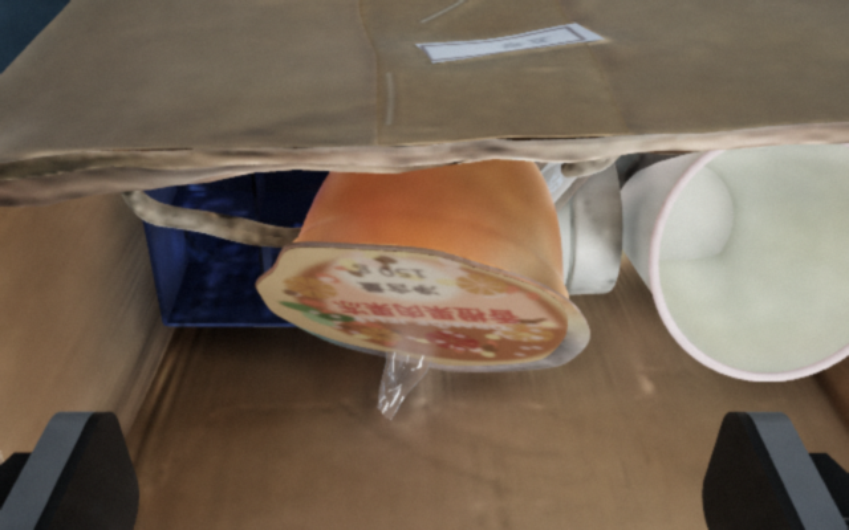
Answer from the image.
Query: How far sideways must you move the gripper to be aligned with the orange jelly cup near [426, 284]?
Result: 1 mm to the right
Query: Teleop check — nudging the hand 30 mm forward, would it still be short of the orange jelly cup near [426, 284]?
Options: No | Yes
Result: Yes
Query: How far forward of the tool tip is the spot at [695, 488], along the tool axis?
Options: 141 mm | 66 mm
Result: 66 mm
Query: How far is it from the fingertips to the spot at [462, 433]?
Options: 67 mm | 127 mm
Result: 127 mm
Query: Tell me how far the end effector's fingertips are from the spot at [187, 78].
Options: 44 mm | 81 mm
Result: 81 mm
Query: The spot at [695, 488] - right of the hand or not?
Options: No | Yes
Result: Yes
